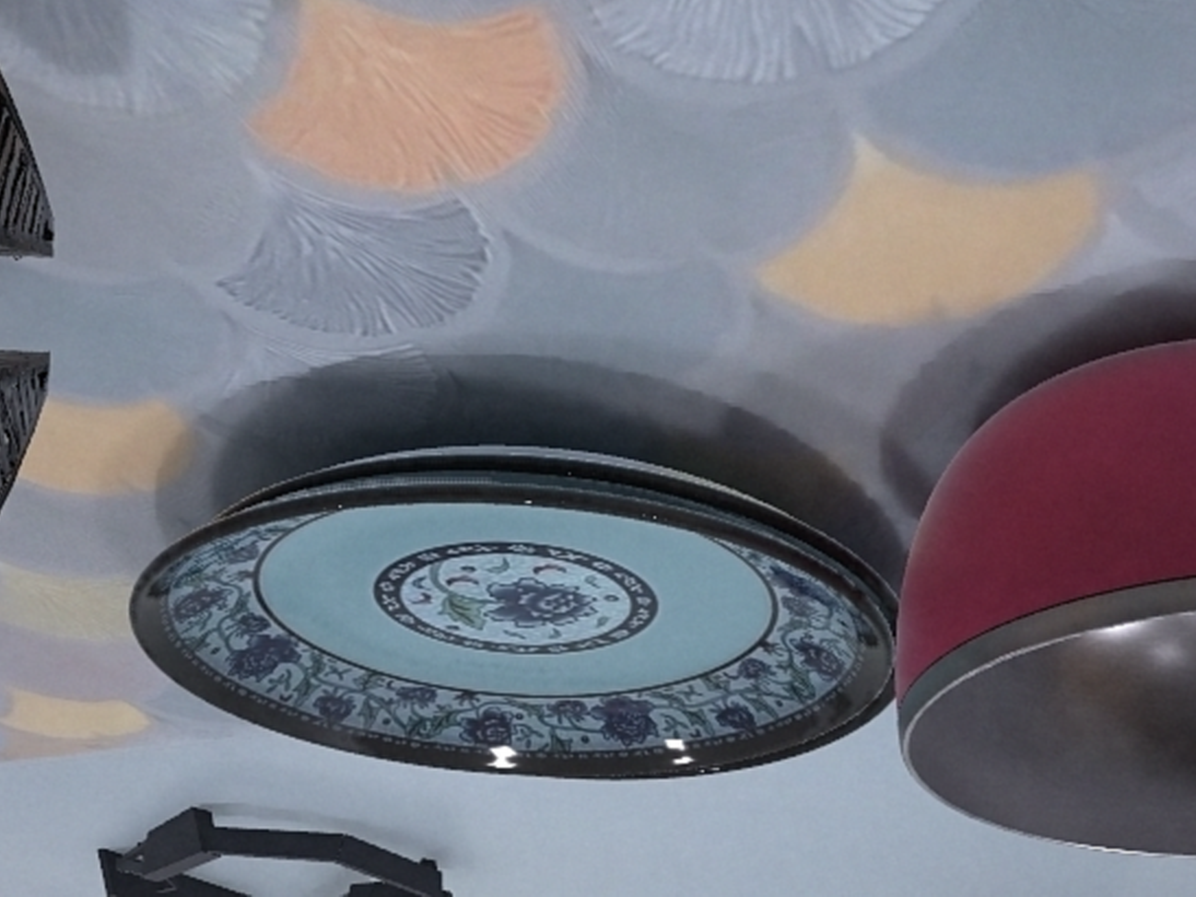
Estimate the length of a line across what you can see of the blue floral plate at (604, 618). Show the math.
Physical size ≈ 17.5 cm
Edge pixels: (129, 599), (893, 647)
Size in pixels = sqrt((893 - 129)^2 + (647 - 599)^2) = 766 px
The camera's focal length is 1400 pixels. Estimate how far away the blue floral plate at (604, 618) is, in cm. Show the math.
Distance = focal length * physical size / size in pixels = 1400 * 17.5 / 766 = 32.0 cm
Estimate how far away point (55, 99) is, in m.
0.24
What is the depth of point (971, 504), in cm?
24.9
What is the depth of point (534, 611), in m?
0.35
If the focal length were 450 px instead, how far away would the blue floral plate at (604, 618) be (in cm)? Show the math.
Distance = focal length * physical size / size in pixels = 450 * 17.5 / 766 = 10.3 cm
